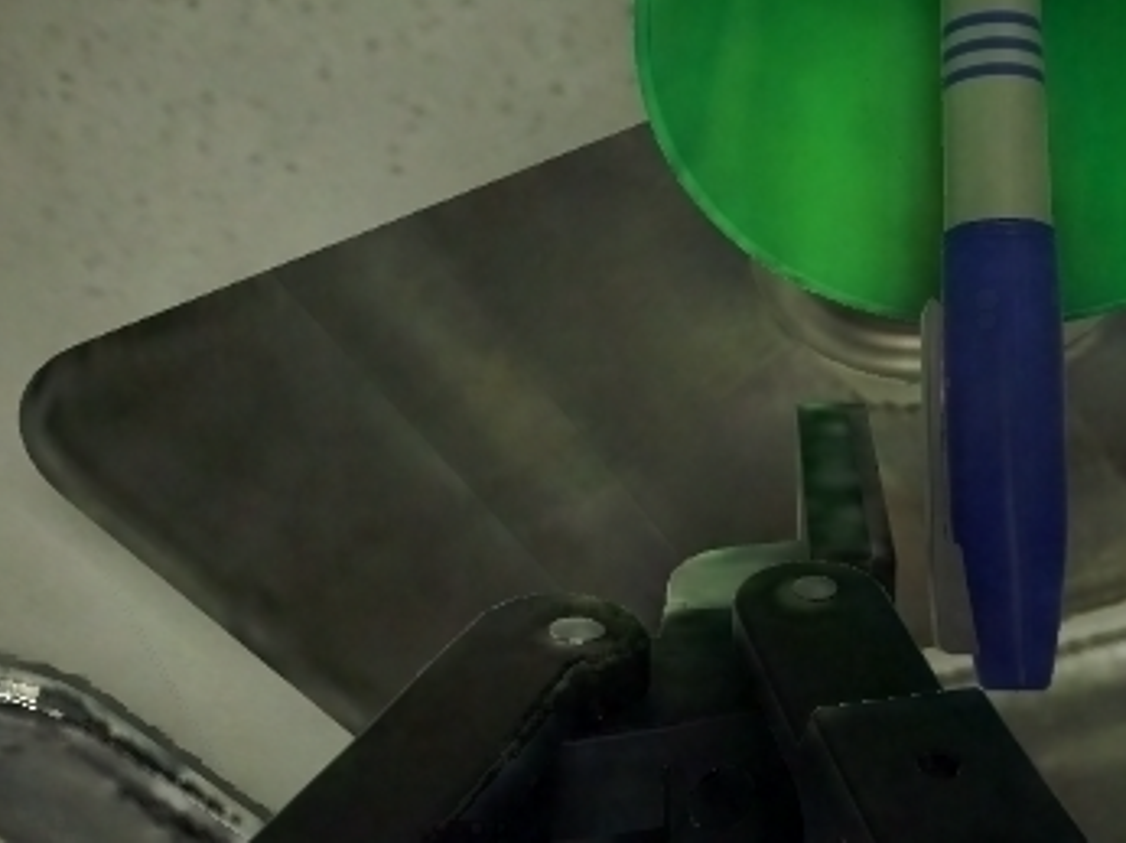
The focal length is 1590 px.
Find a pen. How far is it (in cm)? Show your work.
Pixel: (994, 180)
Edge pixels: (941, 68), (1044, 66)
Apparent size = √((1044 - 941)² + (68 - 66)²) = 103 px
Physical size ≈ 1.1 cm
Distance from the camera = focal length × physical size / apparent size = 1590 × 1.1 / 103 = 17.0 cm
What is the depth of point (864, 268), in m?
0.18
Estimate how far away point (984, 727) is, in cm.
9.8
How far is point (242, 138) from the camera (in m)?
0.26
